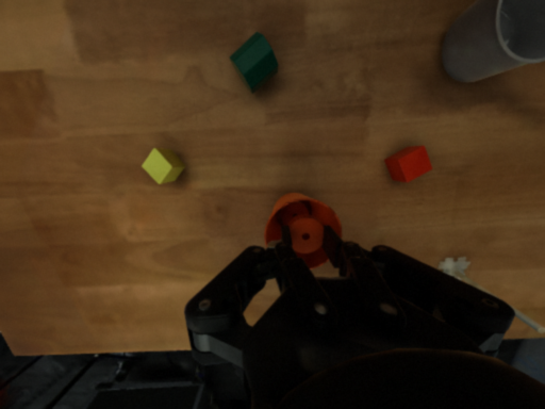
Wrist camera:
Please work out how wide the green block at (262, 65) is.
4.2 centimetres
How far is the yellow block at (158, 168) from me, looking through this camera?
20.3 centimetres
